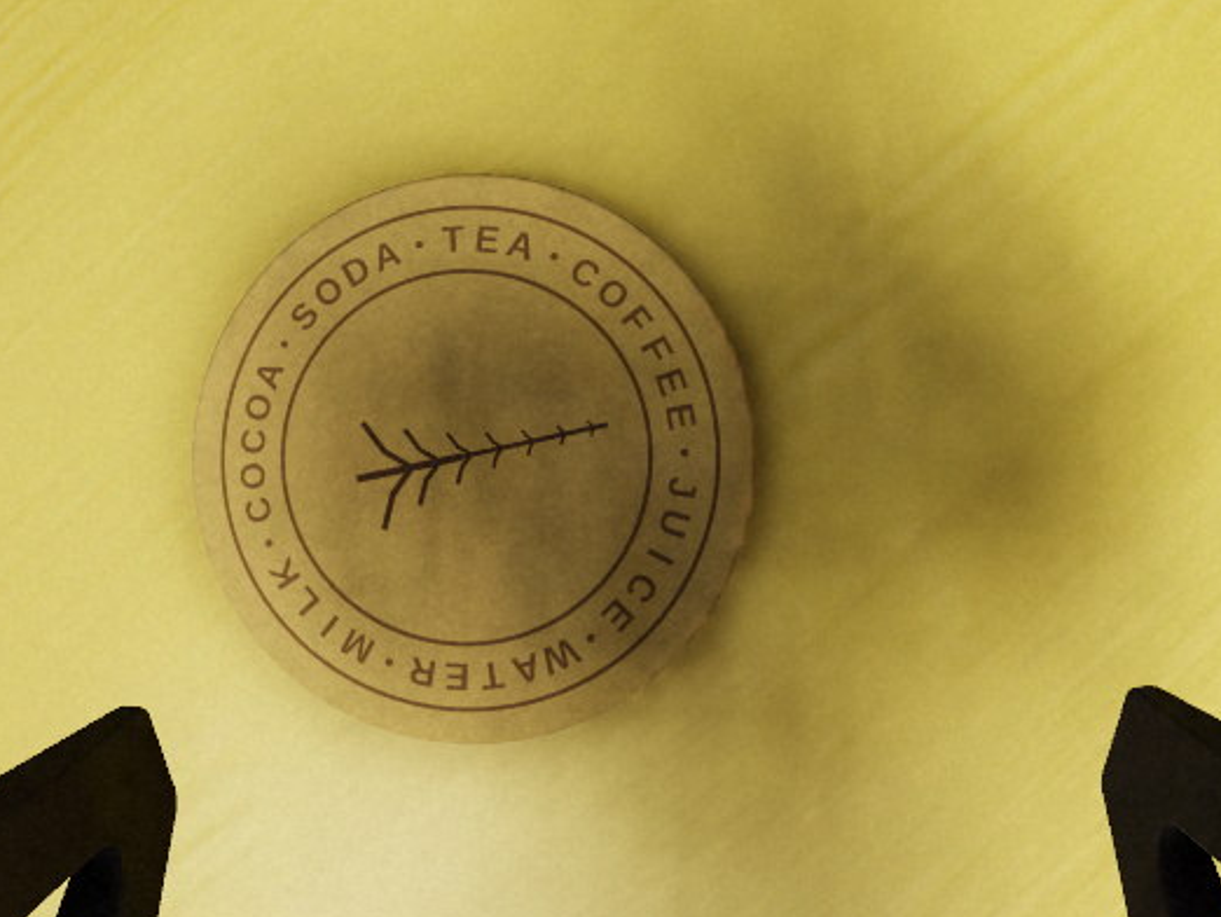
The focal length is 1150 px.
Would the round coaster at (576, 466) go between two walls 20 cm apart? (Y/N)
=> Y
